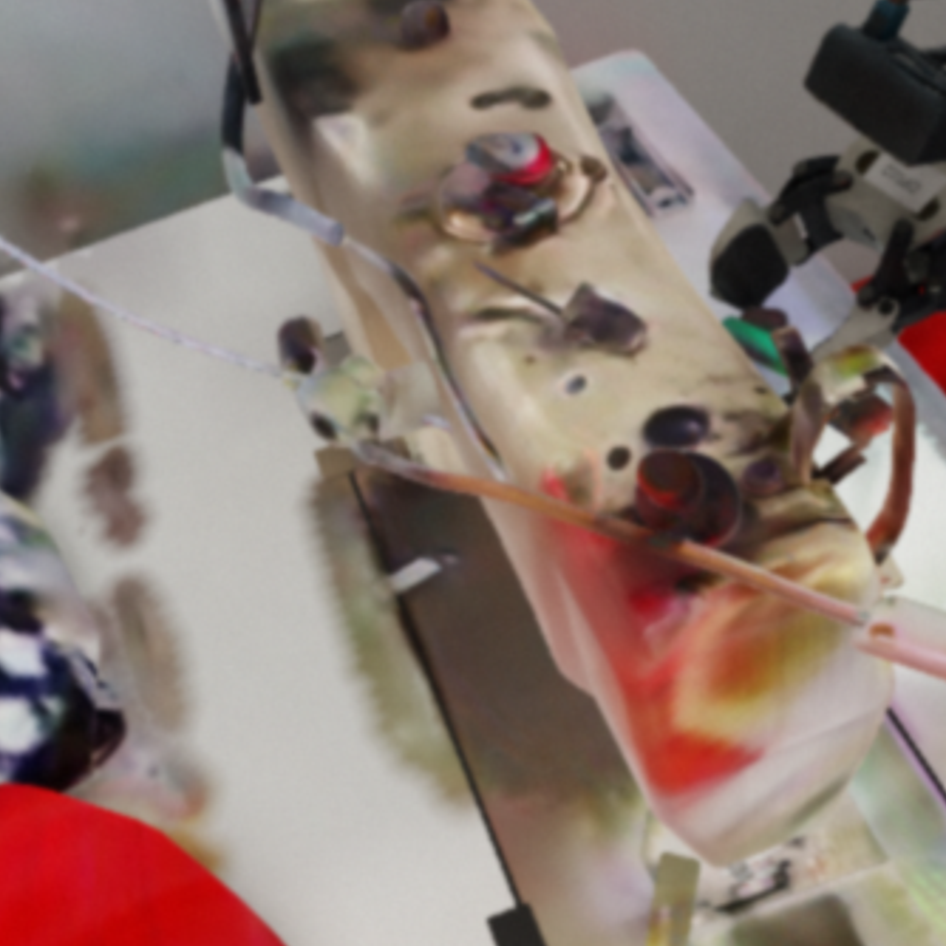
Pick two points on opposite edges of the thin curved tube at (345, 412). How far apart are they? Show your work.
Actual span ~ 3.4 cm
Edge pixels: (333, 444), (367, 357)
Span in the image = sqrt((367 - 333)**2 + (444 - 357)**2) = 93 px
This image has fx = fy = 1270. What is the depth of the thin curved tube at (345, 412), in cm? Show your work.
Depth = focal length * actual span / span in the image = 1270 * 3.4 / 93 = 46.4 cm
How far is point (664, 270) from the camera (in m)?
0.408
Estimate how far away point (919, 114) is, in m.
0.498
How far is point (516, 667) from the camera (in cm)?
59.1
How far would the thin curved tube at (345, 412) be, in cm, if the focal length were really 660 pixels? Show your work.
Depth = focal length * actual span / span in the image = 660 * 3.4 / 93 = 24.1 cm
